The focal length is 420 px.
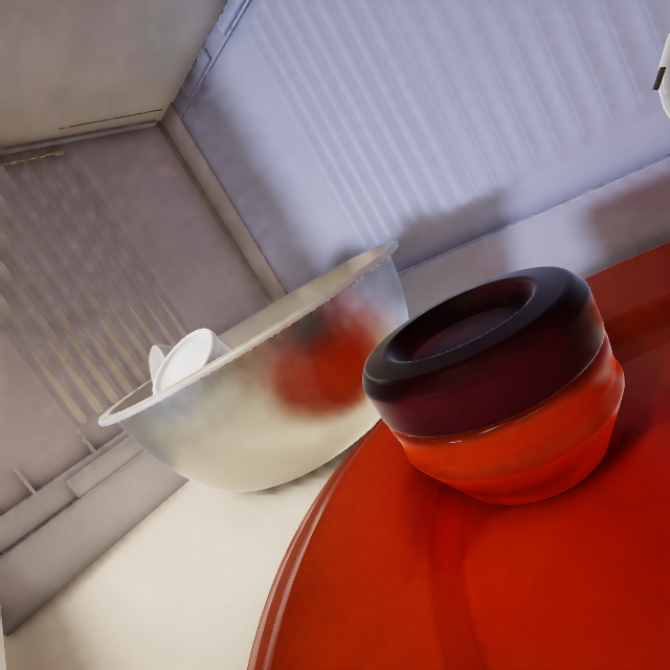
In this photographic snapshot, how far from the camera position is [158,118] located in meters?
0.354

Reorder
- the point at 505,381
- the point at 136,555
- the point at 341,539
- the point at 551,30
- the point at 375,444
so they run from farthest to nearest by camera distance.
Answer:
the point at 136,555, the point at 551,30, the point at 375,444, the point at 341,539, the point at 505,381

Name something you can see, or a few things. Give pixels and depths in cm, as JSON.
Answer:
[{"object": "bowl", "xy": [322, 404], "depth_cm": 17.3}, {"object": "red round container", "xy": [586, 407], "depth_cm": 9.5}, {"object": "dark round lid", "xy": [421, 388], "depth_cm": 9.7}]

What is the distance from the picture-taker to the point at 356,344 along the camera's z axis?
17.7 cm

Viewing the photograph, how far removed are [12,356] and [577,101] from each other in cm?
33.6

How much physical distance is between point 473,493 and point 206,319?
27.8 cm

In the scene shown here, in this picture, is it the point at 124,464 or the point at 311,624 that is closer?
the point at 311,624

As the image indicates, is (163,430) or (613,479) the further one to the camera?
(163,430)

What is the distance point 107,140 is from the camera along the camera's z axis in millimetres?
325

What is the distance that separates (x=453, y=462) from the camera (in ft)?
0.340

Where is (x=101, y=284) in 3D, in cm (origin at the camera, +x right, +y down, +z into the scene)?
(-16.8, -3.6, 30.1)

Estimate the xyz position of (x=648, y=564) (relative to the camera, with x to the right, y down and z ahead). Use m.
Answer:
(0.061, 0.045, 0.082)

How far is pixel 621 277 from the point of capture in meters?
0.173

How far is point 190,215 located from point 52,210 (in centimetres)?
9.9

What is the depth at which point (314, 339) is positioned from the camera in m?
0.166

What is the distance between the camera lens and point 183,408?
0.165 metres

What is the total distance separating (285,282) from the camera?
368mm

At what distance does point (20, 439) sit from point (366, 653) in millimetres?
258
